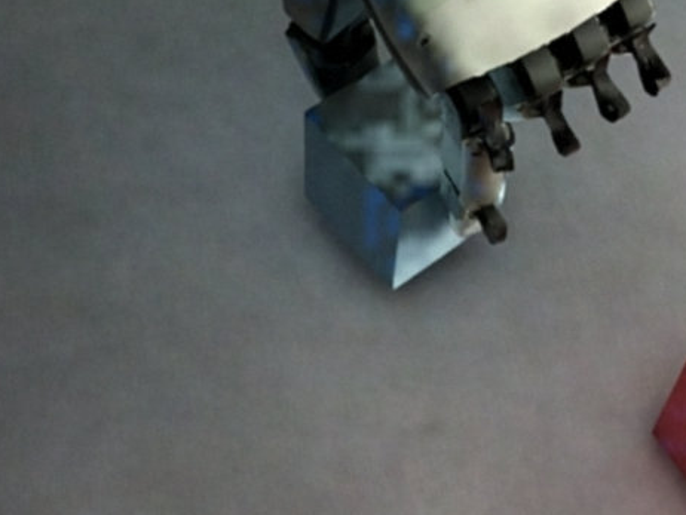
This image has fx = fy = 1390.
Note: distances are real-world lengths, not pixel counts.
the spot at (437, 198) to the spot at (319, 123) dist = 5.4 centimeters
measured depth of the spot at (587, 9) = 44.8 centimeters
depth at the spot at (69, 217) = 60.3 centimeters
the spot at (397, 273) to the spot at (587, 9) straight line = 15.4 centimeters
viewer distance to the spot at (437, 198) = 53.4 centimeters
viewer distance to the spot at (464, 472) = 54.5 centimeters
